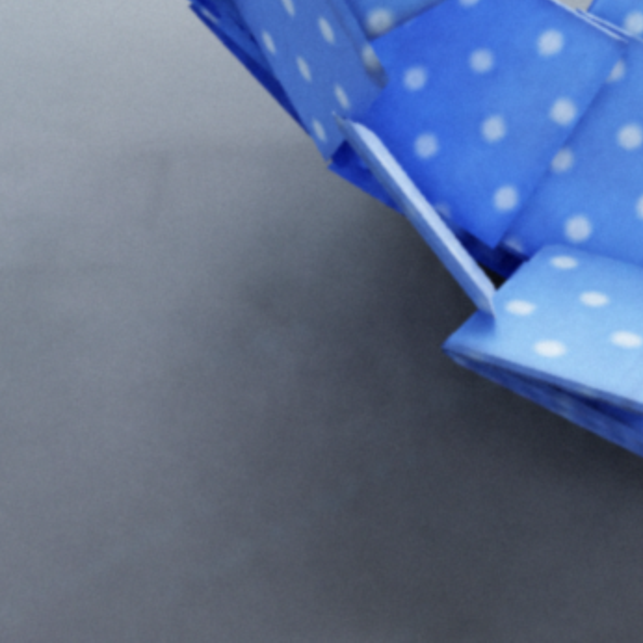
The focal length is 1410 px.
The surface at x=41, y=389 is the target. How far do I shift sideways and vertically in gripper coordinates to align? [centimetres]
13.5 cm to the left, 5.8 cm down.
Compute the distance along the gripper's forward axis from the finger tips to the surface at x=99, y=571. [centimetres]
About 29.8 cm.
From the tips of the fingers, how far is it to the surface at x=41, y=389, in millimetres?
About 388 mm.
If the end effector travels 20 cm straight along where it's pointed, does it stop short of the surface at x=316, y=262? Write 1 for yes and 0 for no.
1
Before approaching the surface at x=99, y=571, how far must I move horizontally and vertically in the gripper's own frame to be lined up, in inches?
4.0 in to the left, 4.0 in down.
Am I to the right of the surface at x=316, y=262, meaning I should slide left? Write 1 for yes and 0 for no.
1
